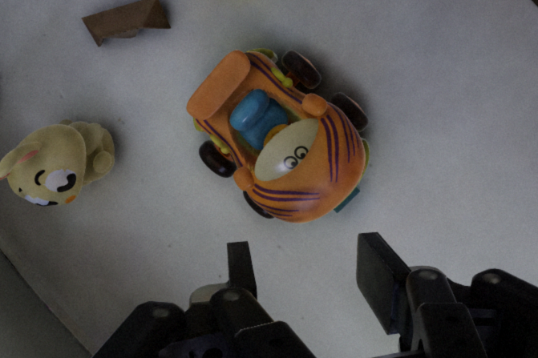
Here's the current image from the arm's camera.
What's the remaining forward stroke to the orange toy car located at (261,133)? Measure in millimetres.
137mm
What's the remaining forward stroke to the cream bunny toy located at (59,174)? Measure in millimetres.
127mm
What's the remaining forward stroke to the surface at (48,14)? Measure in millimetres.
252mm
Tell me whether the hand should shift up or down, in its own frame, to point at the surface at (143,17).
up
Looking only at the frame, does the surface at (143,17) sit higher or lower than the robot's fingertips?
higher
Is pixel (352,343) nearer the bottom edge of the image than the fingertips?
yes
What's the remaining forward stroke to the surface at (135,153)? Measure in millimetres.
209mm
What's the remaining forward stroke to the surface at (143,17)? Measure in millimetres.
198mm
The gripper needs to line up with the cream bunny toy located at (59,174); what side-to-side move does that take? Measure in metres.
left by 0.127m
